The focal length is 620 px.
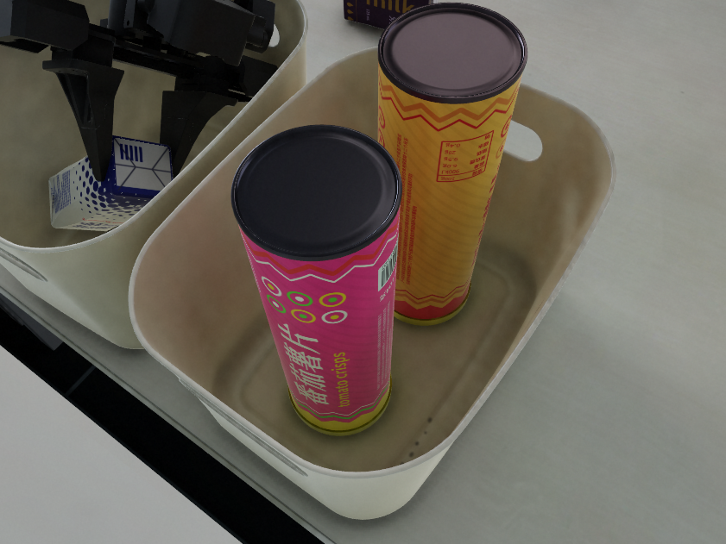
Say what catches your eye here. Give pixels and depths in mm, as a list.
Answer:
- orange chip can (447, 140): 288 mm
- pink chip can (330, 298): 252 mm

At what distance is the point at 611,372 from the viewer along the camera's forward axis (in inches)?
16.80

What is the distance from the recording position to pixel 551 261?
0.418 metres

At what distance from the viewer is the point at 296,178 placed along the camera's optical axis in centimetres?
24.7

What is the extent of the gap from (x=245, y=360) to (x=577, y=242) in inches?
9.18

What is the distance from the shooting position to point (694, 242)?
18.98 inches

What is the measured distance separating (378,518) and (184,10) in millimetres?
315

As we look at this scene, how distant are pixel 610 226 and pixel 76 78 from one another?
1.306 ft

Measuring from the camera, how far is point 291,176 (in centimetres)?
24.7

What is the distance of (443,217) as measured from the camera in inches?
13.28

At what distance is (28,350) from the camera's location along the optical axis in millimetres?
1267

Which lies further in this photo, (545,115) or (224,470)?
(224,470)

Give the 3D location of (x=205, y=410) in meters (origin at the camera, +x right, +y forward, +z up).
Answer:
(-0.106, 0.415, -0.094)

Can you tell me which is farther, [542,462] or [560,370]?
[560,370]

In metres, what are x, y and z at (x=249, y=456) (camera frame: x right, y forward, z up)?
(-0.073, 0.399, -0.120)

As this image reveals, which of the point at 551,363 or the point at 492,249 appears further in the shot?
the point at 492,249

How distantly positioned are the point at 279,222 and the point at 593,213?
184mm

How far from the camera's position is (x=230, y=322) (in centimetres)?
41.1
